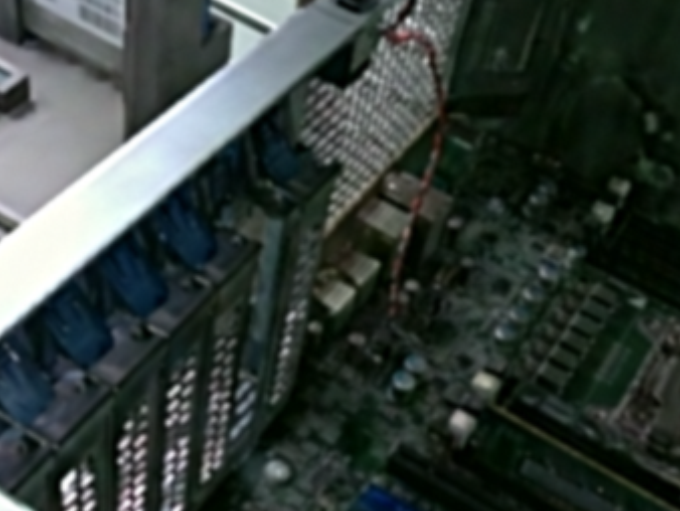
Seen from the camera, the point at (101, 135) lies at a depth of 49.8 cm.
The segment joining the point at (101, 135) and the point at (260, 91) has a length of 24.3 cm.
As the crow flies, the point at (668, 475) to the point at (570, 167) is 16.0 cm.
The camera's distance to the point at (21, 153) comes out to 48.2 cm.
